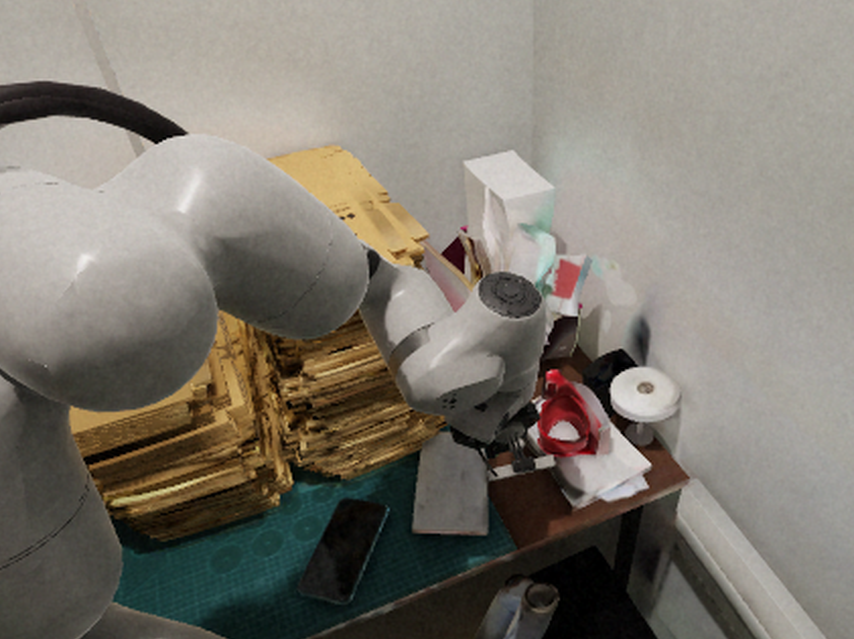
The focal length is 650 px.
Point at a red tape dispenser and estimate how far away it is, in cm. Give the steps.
Pixel: (558, 392)
Endpoints: (574, 381), (574, 455)
Span in the image = 455 - 381 = 74 px
Actual span: about 12.5 cm
Depth = focal length * actual span / span in the image = 650 * 12.5 / 74 = 109.8 cm
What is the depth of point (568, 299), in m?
1.062
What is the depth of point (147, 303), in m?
0.317
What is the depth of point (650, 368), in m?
1.081
